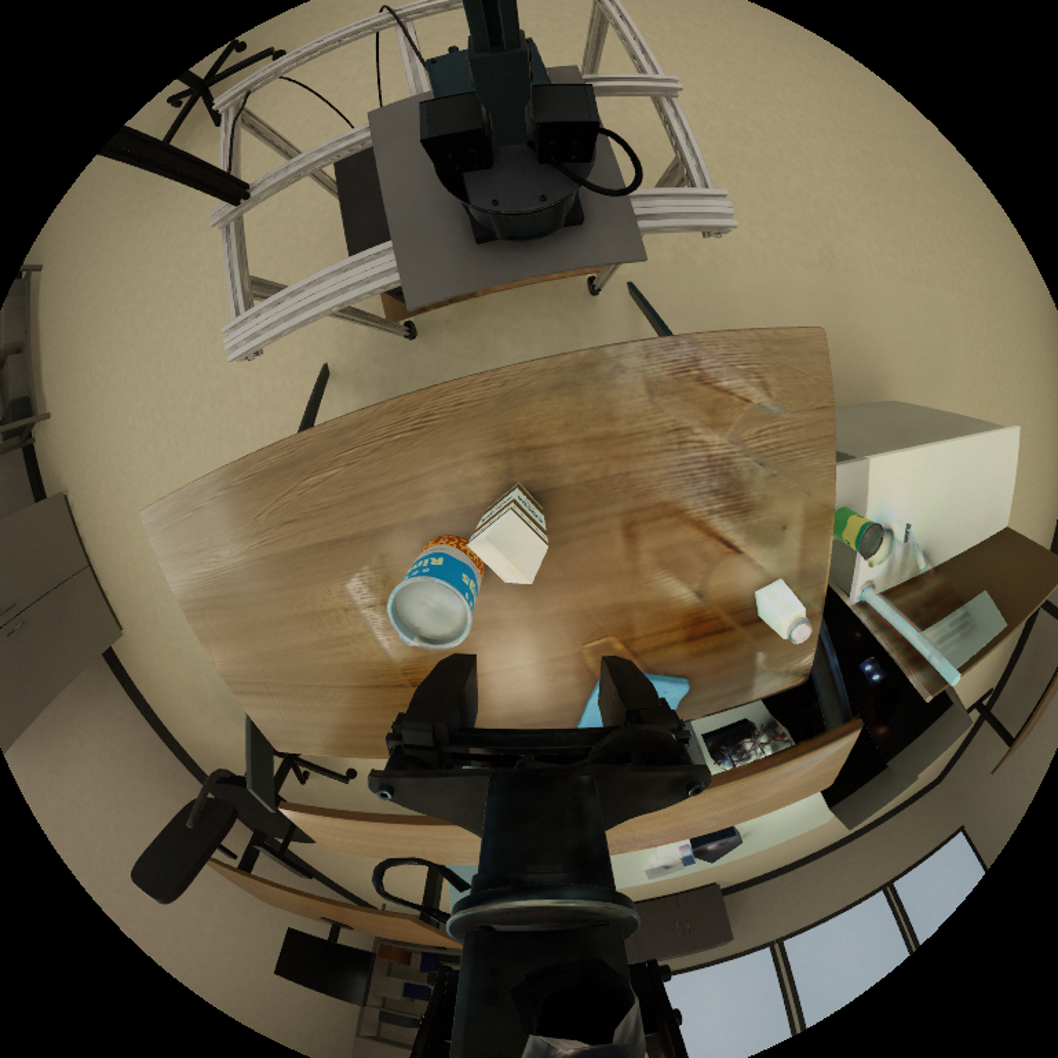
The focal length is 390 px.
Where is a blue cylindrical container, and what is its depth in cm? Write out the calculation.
Location: (433, 599)
Edge pixels: (399, 583), (475, 600)
Size in pixels = sqrt((475 - 399)^2 + (600 - 583)^2) = 78 px
Real size: about 6.0 cm
Distance = focal length * real size / size in pixels = 390 * 6.0 / 78 = 30.0 cm
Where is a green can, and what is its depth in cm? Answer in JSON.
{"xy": [865, 544], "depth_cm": 44.6}
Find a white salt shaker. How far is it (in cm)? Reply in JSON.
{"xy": [777, 612], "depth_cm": 32.8}
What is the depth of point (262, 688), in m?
0.439
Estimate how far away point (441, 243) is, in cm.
25.4
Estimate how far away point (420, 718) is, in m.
0.108
